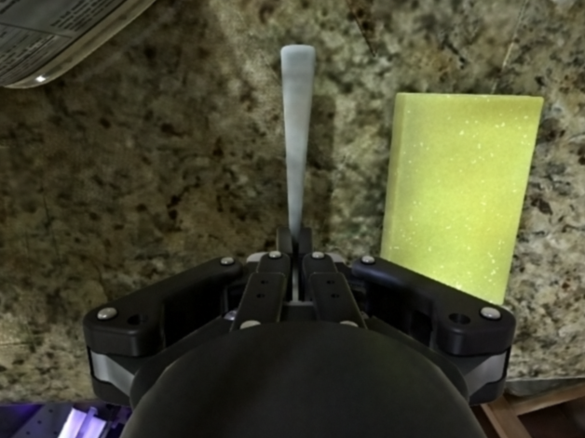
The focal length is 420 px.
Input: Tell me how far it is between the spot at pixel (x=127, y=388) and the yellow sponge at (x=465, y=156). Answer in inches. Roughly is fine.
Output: 7
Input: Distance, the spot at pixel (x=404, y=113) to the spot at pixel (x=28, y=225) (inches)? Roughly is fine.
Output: 8
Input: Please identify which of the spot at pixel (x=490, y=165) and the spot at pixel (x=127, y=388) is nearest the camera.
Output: spot at pixel (x=127, y=388)
